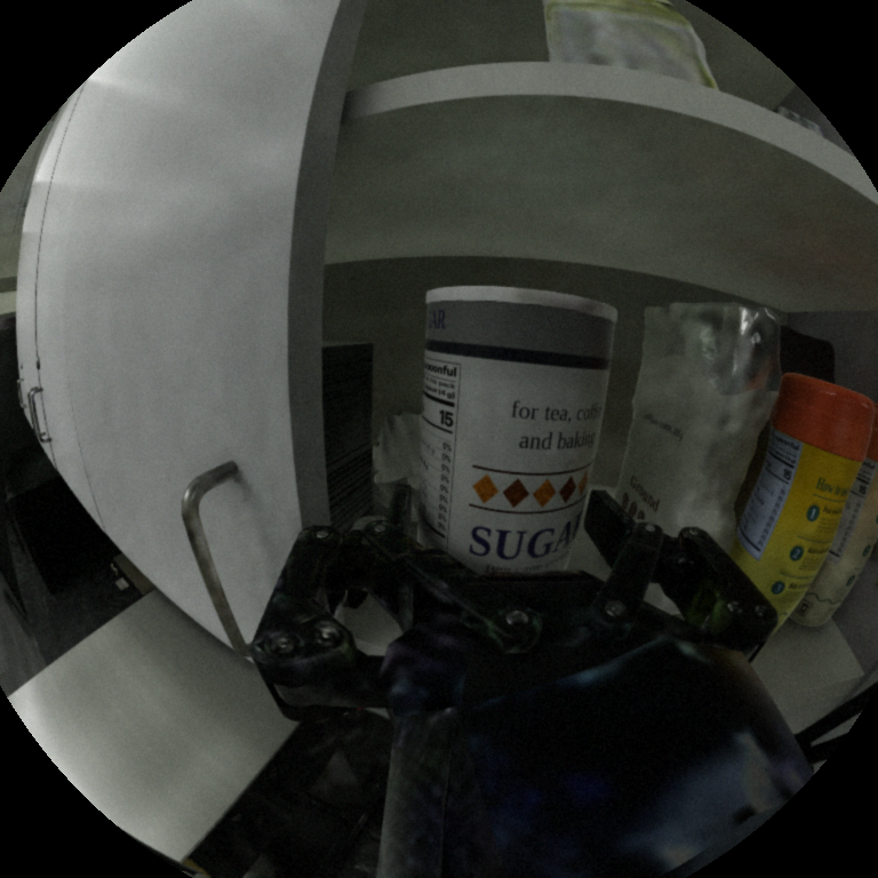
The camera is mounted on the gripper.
- Does point (635,340) appear on the right-hand side relative to the gripper? Format: JSON
- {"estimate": true}
- How far left or right should I steer the arm to line up with point (382,454), in cm? Round it. Format: JSON Positive means right.
- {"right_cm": -9}
- Still short of point (635,340) after the jaws advance 8 cm straight ahead? Format: JSON
- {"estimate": true}
